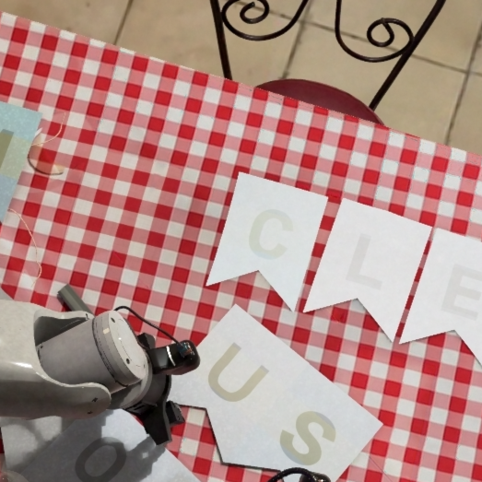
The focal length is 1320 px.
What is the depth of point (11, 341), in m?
1.253
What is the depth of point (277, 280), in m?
1.621
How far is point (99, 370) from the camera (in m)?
1.281
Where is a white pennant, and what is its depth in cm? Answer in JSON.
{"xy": [380, 271], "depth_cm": 162.3}
